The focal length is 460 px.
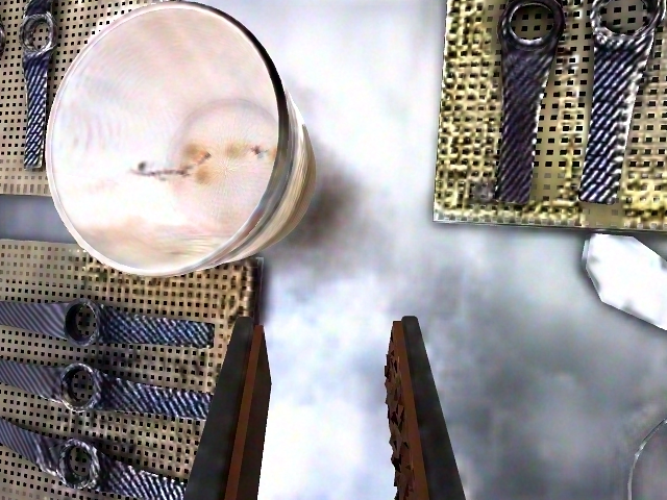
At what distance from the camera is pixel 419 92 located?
31.0 cm

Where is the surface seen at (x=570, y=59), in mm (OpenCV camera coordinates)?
(148, -118, 285)

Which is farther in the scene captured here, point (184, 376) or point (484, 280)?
point (184, 376)

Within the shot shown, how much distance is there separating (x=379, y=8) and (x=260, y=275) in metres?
0.206

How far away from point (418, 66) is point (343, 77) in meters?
0.053

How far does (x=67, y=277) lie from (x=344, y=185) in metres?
0.242

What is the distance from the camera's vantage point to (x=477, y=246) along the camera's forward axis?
0.295 m

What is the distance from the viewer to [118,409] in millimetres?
344

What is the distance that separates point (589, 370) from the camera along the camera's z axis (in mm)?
275

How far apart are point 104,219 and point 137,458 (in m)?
0.193

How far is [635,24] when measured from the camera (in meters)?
0.267

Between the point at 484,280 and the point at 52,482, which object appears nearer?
the point at 484,280

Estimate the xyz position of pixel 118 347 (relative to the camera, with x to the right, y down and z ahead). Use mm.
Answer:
(-168, 76, 357)

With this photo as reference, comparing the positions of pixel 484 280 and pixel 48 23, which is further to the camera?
pixel 48 23

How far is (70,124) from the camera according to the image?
0.877ft

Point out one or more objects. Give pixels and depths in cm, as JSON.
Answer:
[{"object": "small white tissue", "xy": [632, 273], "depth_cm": 26.1}, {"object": "beige bowl", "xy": [218, 136], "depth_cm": 31.4}, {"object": "dark striped strap", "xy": [42, 318], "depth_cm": 36.3}]

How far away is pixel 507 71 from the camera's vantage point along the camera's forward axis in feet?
0.912

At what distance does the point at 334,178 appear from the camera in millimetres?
323
